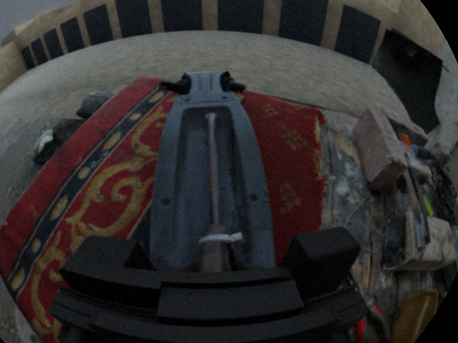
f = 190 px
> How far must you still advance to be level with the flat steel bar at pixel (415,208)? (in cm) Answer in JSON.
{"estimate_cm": 4.7}
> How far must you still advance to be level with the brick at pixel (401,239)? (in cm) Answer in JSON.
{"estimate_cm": 2.3}
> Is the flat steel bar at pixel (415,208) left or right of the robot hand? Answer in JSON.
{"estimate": "right"}
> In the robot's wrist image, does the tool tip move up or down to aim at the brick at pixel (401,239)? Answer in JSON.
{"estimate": "down"}
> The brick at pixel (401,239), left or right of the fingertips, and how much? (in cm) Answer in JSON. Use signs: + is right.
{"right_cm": 33.0}
